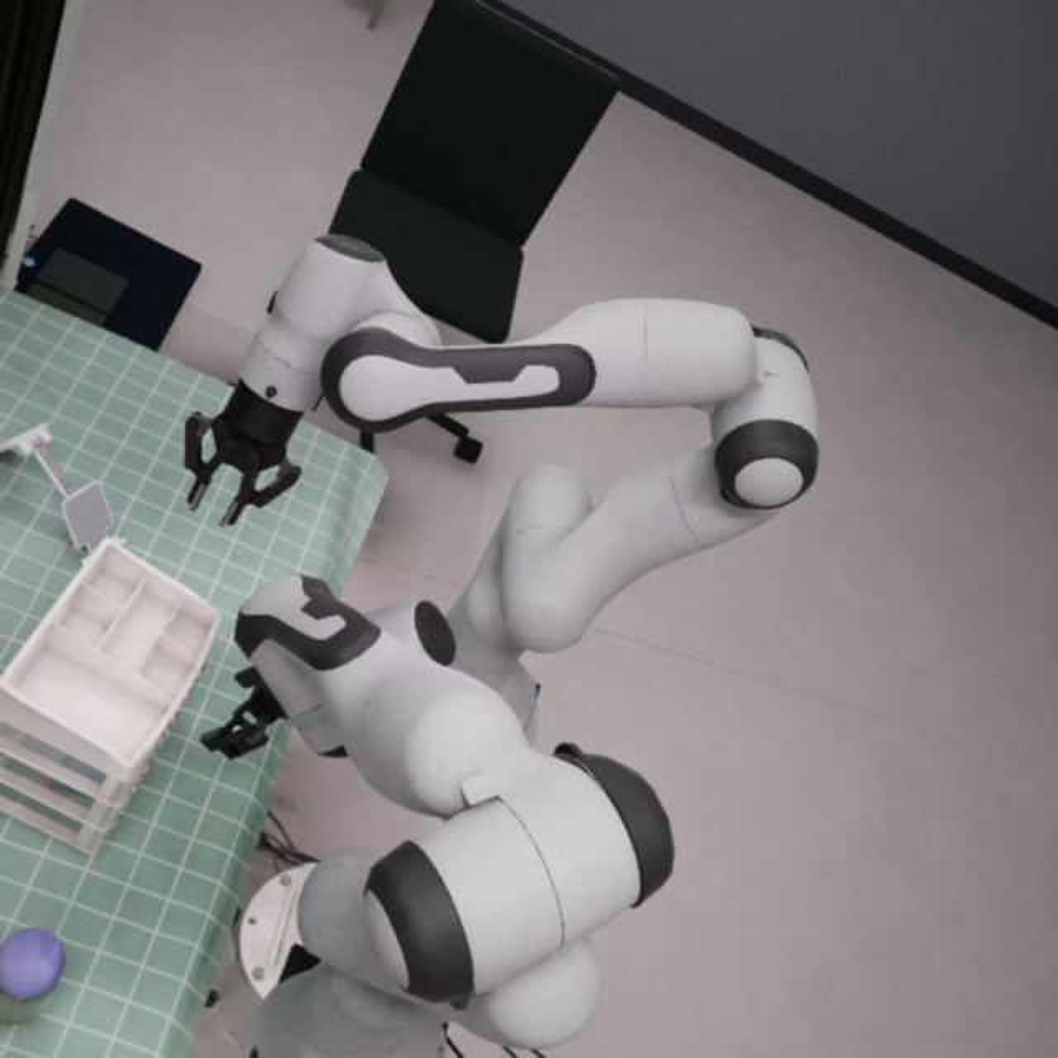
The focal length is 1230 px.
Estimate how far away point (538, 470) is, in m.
1.508
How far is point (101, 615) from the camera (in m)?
1.313
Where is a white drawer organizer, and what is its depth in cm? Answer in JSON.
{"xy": [142, 625], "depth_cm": 134.3}
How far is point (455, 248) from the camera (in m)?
2.751
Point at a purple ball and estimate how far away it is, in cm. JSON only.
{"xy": [25, 957], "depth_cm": 116.5}
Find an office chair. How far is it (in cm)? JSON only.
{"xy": [467, 121], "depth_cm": 265.2}
